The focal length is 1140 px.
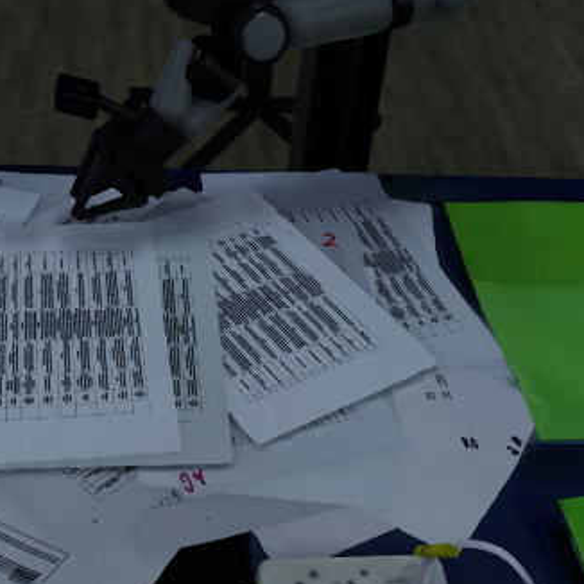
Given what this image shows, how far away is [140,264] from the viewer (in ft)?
3.83

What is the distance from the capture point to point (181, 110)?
112.0cm

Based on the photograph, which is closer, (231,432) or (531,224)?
(231,432)

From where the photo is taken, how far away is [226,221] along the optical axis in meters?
1.24

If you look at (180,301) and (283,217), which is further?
(283,217)

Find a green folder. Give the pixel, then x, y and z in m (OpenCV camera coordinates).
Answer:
(559,291), at (0.287, -0.001, 1.222)

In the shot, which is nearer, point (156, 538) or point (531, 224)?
point (156, 538)

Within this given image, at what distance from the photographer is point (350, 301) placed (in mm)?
1160

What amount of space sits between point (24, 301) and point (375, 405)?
0.35 metres

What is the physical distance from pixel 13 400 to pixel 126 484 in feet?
0.45

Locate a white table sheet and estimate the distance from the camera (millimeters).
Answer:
(326, 352), 1098 millimeters

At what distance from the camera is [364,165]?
167.3 centimetres

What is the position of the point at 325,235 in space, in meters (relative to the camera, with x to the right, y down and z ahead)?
(0.037, -0.062, 1.255)

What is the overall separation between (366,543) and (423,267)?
38.3 centimetres

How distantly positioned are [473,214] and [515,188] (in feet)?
0.28

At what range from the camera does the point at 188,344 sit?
3.554 feet

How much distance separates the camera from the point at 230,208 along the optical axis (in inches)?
49.68

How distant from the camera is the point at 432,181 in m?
1.36

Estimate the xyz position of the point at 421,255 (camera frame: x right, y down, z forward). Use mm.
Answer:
(142, -40, 1248)
